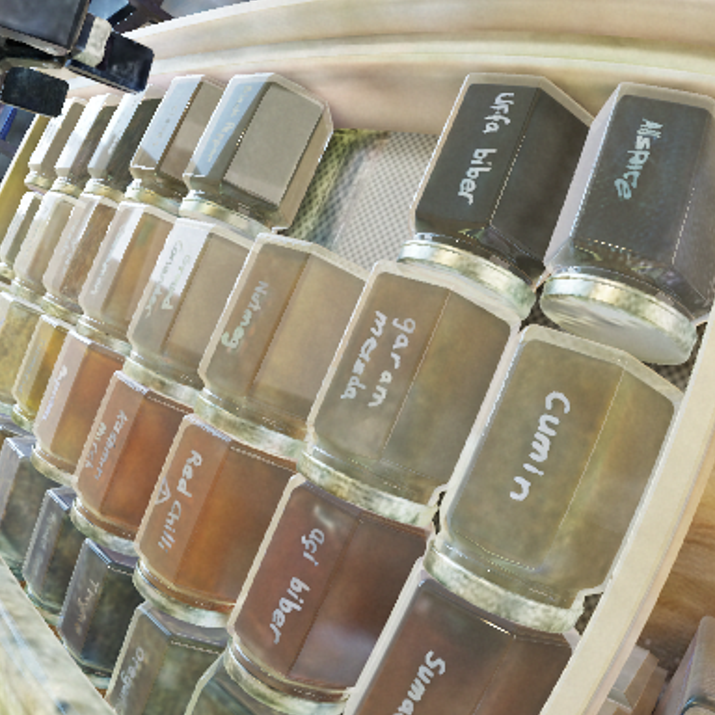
nearer the camera, the spice jar at column 259, row 151 or the point at column 41, row 84 ... The point at column 41, row 84.
the point at column 650, row 507 depth value ... 16.8 cm.
distant one of the point at column 695, row 455, the point at column 216, row 53 ... The point at column 216, row 53.
sensor-to-point at column 235, row 665 distance ... 24.7 cm.
